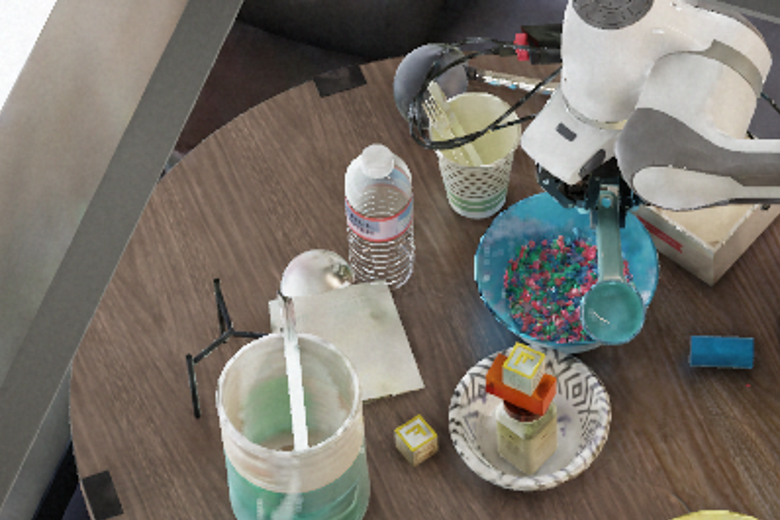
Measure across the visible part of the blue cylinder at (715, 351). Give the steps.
Real size ≈ 6.1 cm
Edge pixels: (690, 350), (754, 353)
Size in the image = √((754 - 690)² + (353 - 350)²) = 64 px
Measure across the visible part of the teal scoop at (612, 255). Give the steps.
Real size ≈ 14.2 cm
Edge pixels: (612, 192), (612, 344)
Size in the image = 344 - 192 = 152 px
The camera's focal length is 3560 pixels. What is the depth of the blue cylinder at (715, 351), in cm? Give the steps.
Depth = focal length × real size / size in the image = 3560 × 6.1 / 64 = 339.3 cm
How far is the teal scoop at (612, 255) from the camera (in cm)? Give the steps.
Depth = focal length × real size / size in the image = 3560 × 14.2 / 152 = 332.6 cm
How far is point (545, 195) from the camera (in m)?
3.44
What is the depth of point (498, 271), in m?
3.44
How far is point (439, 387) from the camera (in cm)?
340.9
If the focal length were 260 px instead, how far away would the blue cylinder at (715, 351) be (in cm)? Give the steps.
Depth = focal length × real size / size in the image = 260 × 6.1 / 64 = 24.8 cm
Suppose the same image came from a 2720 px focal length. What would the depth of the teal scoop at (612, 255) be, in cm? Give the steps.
Depth = focal length × real size / size in the image = 2720 × 14.2 / 152 = 254.1 cm
